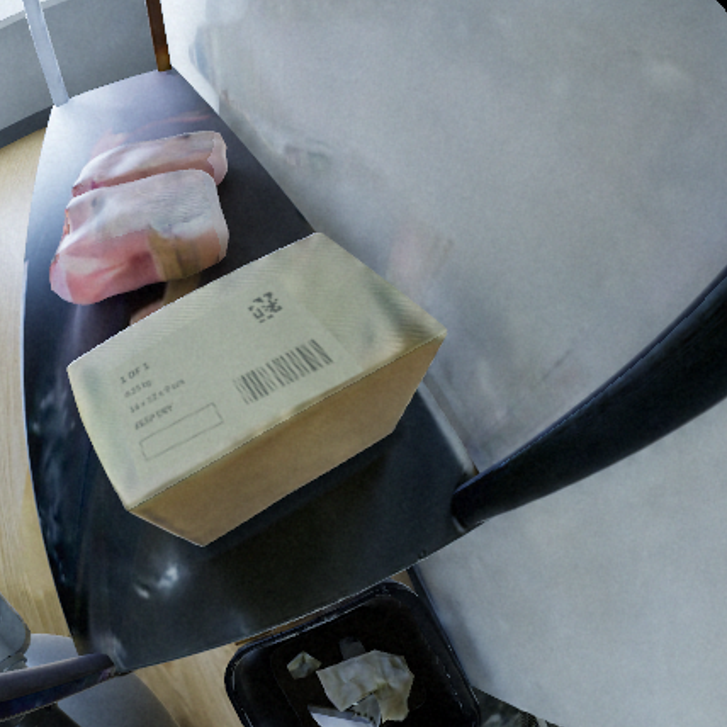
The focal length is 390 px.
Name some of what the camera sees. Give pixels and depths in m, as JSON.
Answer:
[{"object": "cardboard box", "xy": [228, 355], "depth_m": 0.138}, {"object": "pink packet", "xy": [111, 223], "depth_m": 0.230}, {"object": "crumpled scrap", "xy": [383, 688], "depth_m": 0.316}]

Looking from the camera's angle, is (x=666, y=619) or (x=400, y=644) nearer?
(x=666, y=619)

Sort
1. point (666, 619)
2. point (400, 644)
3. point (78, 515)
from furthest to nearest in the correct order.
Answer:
1. point (400, 644)
2. point (78, 515)
3. point (666, 619)

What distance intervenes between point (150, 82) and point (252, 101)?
347 millimetres

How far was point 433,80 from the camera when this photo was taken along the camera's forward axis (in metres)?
0.185

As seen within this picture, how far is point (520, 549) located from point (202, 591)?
22.6 cm

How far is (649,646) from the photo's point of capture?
0.140 m

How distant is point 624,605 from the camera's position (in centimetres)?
16.2

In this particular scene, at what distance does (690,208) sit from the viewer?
9.8 cm

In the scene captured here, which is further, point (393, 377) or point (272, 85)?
point (272, 85)

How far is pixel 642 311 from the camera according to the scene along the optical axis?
0.436 feet

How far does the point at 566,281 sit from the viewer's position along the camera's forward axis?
16.7cm

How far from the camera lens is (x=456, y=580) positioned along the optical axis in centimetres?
38.0

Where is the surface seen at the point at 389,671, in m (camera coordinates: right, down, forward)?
(0.043, 0.337, 0.333)

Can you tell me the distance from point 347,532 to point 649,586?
180 millimetres

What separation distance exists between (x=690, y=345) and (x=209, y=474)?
0.496 ft

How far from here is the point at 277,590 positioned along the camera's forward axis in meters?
0.187

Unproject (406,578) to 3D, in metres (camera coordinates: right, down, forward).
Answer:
(0.072, 0.309, 0.502)
